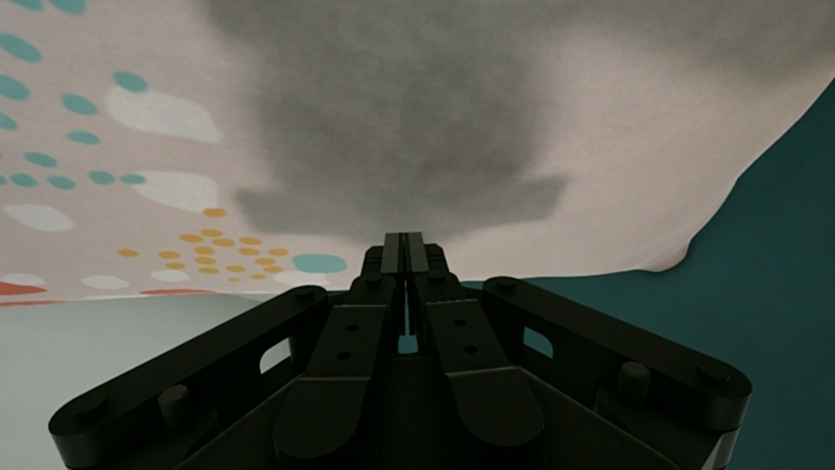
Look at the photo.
1. How far forward must the end effector still travel before its fingertips come level with the point at <104, 244> in mm?
Approximately 26 mm.
2. Sideways, where's the point at <104, 244> compared to the fingertips in mm?
Left by 125 mm.
3. What is the separation between the fingertips and the point at <529, 220> in mm?
Approximately 65 mm.
4. How far in front of the end effector tip, along its axis, is the point at <637, 245> in mm?
Approximately 71 mm.
5. How far should you strafe to line up with the point at <637, 245> in mm?
Right by 132 mm.
